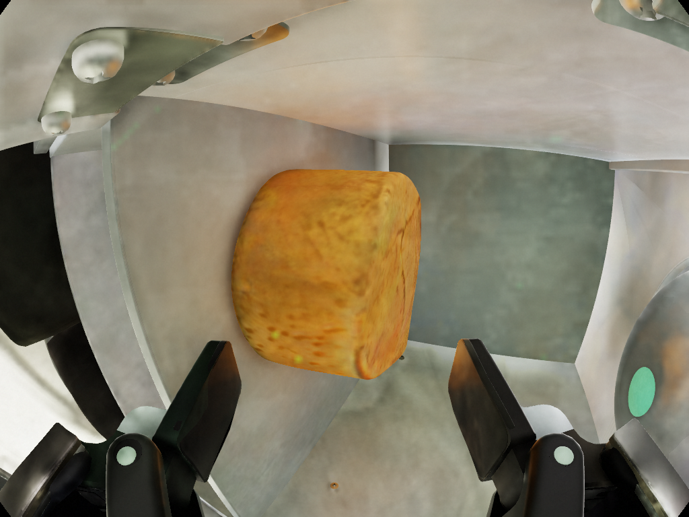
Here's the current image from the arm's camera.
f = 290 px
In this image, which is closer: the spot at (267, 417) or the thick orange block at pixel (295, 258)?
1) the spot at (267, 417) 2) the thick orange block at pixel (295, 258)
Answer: 2
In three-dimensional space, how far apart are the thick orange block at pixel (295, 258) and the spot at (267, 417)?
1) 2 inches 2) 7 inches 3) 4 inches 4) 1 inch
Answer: 3
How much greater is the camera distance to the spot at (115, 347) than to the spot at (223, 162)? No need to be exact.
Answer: 2 inches.
